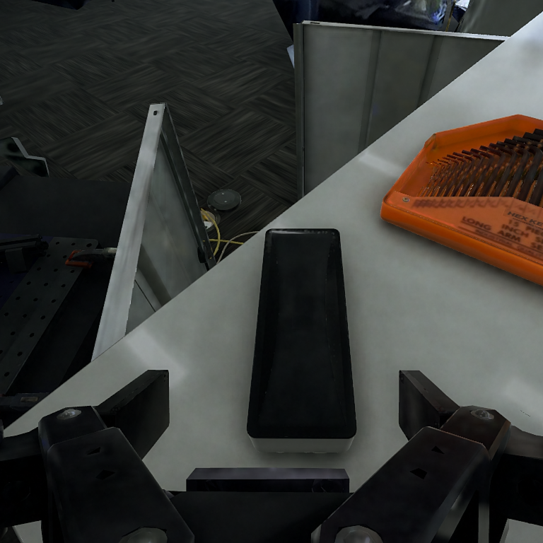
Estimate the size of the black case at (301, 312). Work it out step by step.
True size ≈ 12.3 cm
Edge pixels: (301, 228), (301, 452)
Apparent size = 452 - 228 = 224 px
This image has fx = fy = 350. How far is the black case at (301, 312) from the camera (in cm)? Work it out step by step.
Depth = focal length * true size / apparent size = 350 * 12.3 / 224 = 19.2 cm
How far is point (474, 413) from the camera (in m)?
0.08
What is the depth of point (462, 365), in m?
0.19
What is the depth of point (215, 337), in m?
0.21
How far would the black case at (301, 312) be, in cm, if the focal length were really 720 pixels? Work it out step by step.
Depth = focal length * true size / apparent size = 720 * 12.3 / 224 = 39.5 cm
